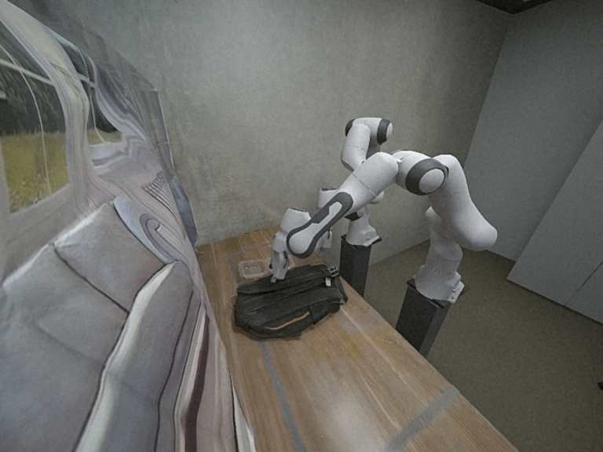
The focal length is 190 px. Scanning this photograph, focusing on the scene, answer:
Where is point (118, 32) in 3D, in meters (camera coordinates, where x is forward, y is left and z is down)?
(0.828, 0.779, -0.823)

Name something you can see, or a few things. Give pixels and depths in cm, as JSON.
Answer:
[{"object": "black backpack", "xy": [307, 297], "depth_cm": 81.6}, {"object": "clear clamshell container", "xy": [251, 271], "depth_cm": 105.4}]

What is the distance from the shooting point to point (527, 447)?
1.041 metres

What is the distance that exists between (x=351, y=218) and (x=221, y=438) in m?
0.758

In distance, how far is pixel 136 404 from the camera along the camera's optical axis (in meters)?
0.271

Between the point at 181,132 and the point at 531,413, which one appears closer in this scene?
the point at 181,132

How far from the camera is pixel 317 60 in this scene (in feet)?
4.053

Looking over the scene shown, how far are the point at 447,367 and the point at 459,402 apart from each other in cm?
114.6

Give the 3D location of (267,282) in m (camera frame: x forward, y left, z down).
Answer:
(0.906, 0.159, 0.261)

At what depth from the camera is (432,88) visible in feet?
5.816

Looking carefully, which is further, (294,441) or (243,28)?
(243,28)

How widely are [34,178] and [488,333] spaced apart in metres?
2.454

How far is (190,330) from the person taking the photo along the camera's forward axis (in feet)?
1.493

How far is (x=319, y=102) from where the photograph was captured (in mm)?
1342

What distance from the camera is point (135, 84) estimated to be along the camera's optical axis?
909mm

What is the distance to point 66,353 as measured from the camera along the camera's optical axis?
0.706ft

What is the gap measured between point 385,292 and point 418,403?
5.120ft

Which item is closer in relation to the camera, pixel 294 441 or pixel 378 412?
pixel 294 441
